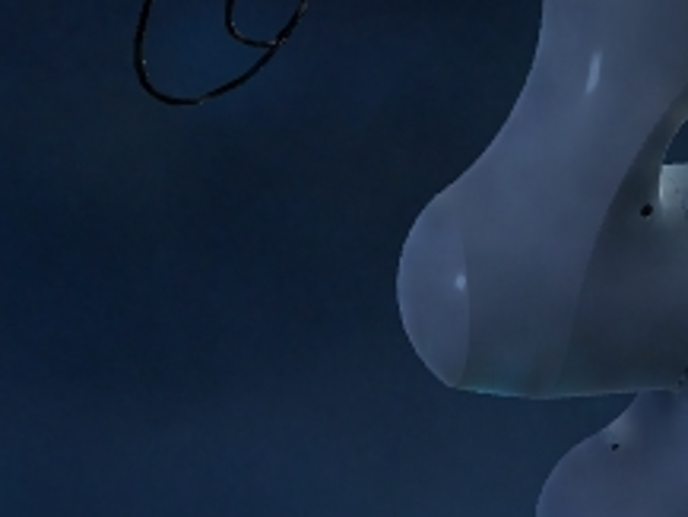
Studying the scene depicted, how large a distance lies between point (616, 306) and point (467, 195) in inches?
3.41

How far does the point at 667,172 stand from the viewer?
42.22 inches

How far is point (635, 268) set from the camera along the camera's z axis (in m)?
1.03

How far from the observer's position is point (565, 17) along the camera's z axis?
103.2 cm

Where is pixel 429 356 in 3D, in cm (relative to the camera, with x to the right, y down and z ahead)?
(4.1, 4.6, 106.0)

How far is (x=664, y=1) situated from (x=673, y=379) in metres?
0.18

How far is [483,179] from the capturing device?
41.34 inches

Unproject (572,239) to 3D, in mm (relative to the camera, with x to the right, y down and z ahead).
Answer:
(105, -9, 1025)

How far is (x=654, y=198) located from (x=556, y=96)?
2.57 inches

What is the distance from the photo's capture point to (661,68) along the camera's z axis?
1012 mm

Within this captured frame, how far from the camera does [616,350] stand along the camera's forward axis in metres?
1.04

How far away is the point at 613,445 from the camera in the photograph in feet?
3.68

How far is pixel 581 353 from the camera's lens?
1040 millimetres

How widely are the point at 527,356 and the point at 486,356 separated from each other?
0.02m

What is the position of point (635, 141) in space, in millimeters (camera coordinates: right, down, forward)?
(133, -53, 1017)

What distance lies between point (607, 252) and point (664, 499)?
13.7 centimetres

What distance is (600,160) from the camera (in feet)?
3.35
